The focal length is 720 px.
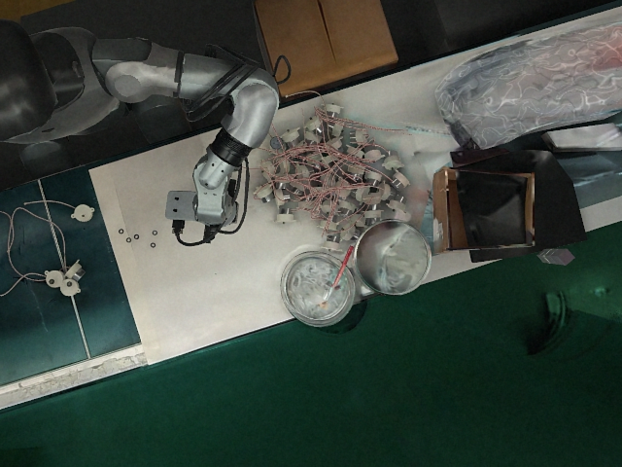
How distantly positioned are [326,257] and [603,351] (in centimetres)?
54.2

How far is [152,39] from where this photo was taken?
2121 millimetres

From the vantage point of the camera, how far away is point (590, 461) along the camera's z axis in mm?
1319

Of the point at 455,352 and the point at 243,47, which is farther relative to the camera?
the point at 243,47

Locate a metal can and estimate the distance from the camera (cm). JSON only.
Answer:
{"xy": [402, 261], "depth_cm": 126.9}

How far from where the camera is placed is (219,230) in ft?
3.837

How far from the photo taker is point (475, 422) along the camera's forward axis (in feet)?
4.341

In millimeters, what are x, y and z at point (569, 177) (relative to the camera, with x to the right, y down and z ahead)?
(476, -103, 1332)

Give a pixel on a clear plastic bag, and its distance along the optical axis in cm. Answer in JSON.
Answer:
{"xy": [521, 87], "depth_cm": 129.8}

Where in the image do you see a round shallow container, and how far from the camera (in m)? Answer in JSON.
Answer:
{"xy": [312, 306], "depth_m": 1.331}

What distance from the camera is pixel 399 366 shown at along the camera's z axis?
1.330 m

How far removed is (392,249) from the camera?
4.165 feet

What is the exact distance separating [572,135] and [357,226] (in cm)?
43.0

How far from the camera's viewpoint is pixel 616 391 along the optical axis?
1330mm

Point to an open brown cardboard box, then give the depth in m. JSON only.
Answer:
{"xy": [446, 210], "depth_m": 1.245}

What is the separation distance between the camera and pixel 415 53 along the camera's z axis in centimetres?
212.4

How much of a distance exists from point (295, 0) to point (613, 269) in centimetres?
89.3

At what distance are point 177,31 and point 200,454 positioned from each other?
1298 mm

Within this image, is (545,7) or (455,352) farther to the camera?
(545,7)

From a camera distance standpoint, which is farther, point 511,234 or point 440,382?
point 440,382

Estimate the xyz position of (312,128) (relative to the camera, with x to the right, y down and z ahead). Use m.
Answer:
(0.003, -0.194, 1.337)
